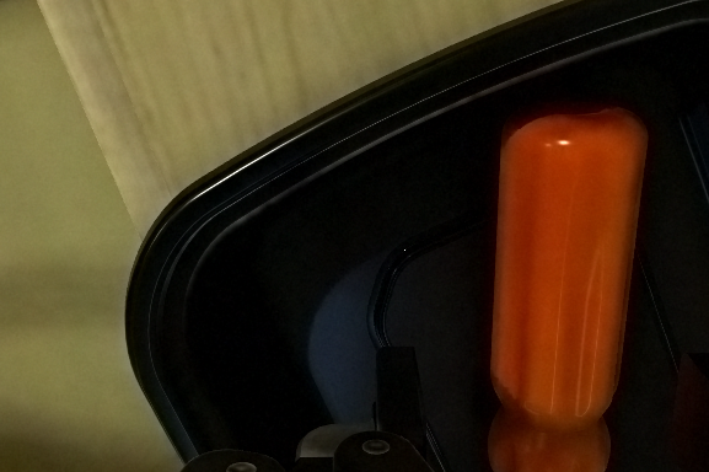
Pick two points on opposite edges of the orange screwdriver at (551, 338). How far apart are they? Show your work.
Real size ≈ 3.0 cm
Endpoints: (491, 332), (622, 347)
Size in pixels = √((622 - 491)² + (347 - 332)²) = 132 px
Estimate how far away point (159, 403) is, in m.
0.16
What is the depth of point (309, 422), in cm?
21.4
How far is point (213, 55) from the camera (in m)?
0.19
